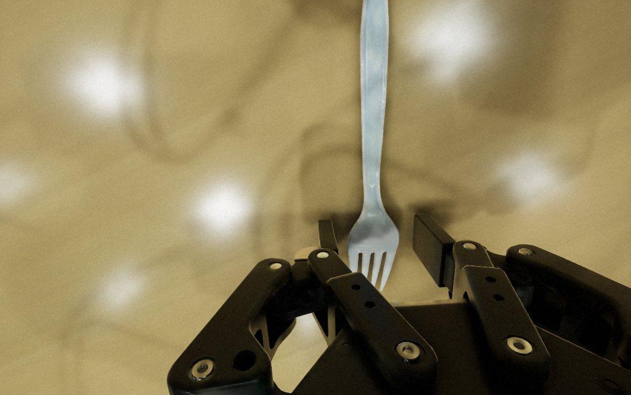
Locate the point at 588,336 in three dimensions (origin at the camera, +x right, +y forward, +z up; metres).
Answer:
(0.090, 0.104, -0.045)

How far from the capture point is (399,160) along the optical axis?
0.519ft

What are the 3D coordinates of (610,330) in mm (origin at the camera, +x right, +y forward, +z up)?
(95, 102, -43)

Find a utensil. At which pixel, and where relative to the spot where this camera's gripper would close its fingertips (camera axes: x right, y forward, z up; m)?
[367,229], offset (-0.005, -0.019, 0.002)

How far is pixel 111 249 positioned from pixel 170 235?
0.115 feet

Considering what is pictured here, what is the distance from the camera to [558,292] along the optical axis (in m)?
0.113

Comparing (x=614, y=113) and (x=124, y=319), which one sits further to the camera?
(x=124, y=319)

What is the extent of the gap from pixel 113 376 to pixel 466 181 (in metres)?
0.249

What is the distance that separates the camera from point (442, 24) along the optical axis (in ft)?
0.450

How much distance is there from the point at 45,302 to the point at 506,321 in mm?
233

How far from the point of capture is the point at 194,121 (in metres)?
0.150

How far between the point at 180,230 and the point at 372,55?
0.130 m

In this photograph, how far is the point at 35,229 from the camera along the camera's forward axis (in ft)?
0.551

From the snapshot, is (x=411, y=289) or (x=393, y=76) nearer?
(x=393, y=76)

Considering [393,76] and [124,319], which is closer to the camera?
[393,76]

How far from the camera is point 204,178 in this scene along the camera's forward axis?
0.160m

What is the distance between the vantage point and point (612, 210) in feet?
0.558

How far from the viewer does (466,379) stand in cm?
7.1
